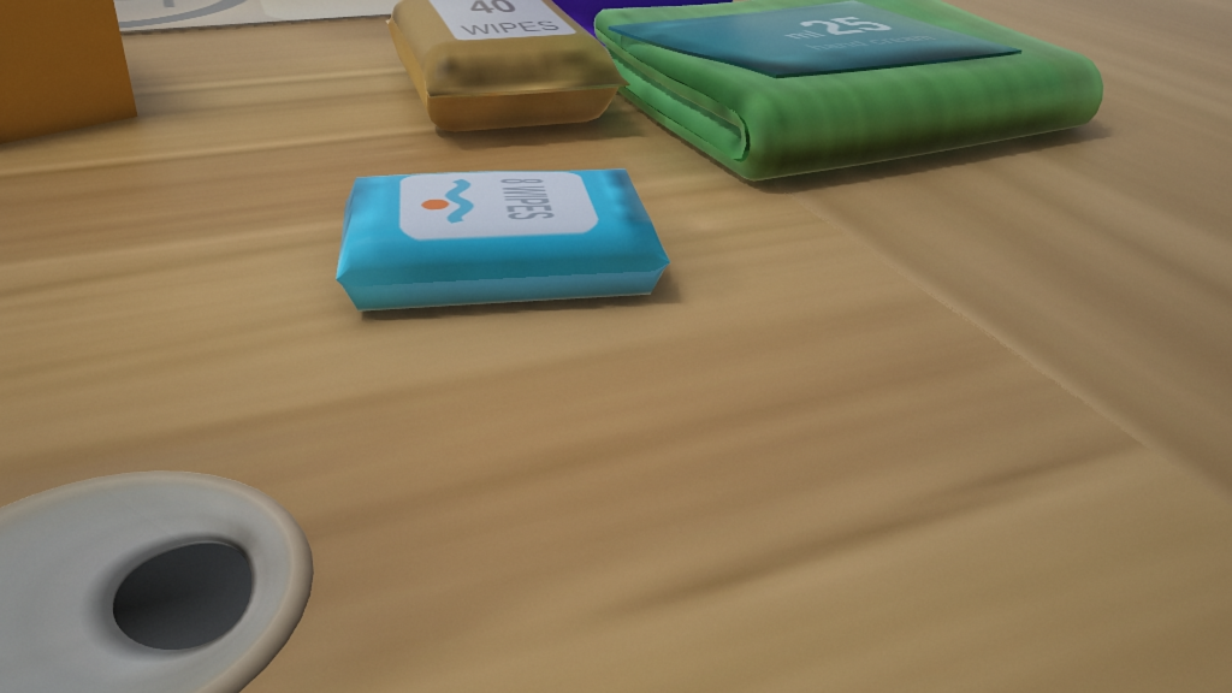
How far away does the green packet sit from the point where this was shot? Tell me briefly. The green packet is at a depth of 15.9 in.
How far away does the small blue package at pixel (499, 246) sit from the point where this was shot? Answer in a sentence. The small blue package at pixel (499, 246) is at a depth of 10.6 in.
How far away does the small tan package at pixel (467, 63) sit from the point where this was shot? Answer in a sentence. The small tan package at pixel (467, 63) is at a depth of 15.2 in.
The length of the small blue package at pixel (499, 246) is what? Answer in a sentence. The span of the small blue package at pixel (499, 246) along its longest direction is 3.1 in.
